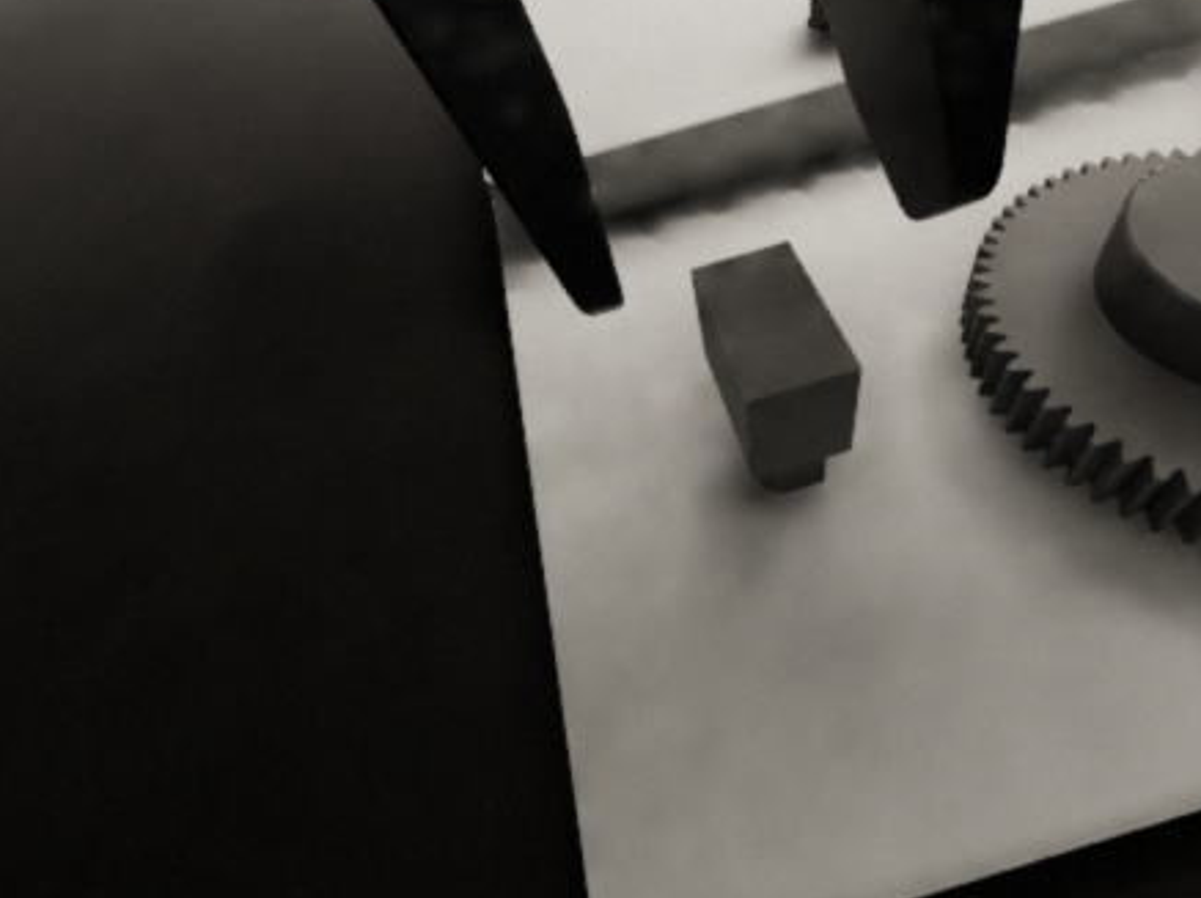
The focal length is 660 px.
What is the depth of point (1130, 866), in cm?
6.5
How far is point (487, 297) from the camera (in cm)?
13.2
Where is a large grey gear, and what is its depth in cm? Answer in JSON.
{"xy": [1103, 344], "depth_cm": 8.2}
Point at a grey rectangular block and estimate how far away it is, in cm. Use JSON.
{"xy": [770, 297], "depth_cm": 7.4}
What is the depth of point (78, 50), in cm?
26.0
